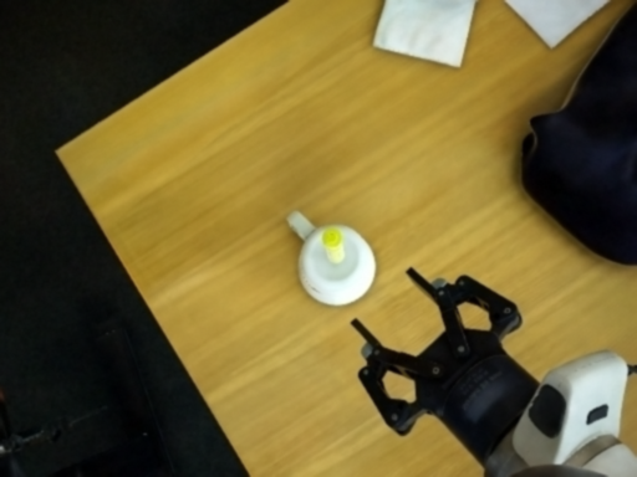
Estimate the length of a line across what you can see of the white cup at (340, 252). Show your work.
True size ≈ 8.1 cm
Edges: (298, 262), (369, 247)
Apparent size = √((369 − 298)² + (262 − 247)²) = 73 px
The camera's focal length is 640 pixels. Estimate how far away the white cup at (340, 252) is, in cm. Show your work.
Depth = focal length × true size ÷ apparent size = 640 × 8.1 ÷ 73 = 71.0 cm
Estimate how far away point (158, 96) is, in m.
0.851
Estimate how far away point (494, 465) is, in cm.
43.6
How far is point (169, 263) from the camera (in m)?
0.812
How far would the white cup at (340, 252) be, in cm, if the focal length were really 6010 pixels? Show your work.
Depth = focal length × true size ÷ apparent size = 6010 × 8.1 ÷ 73 = 666.9 cm
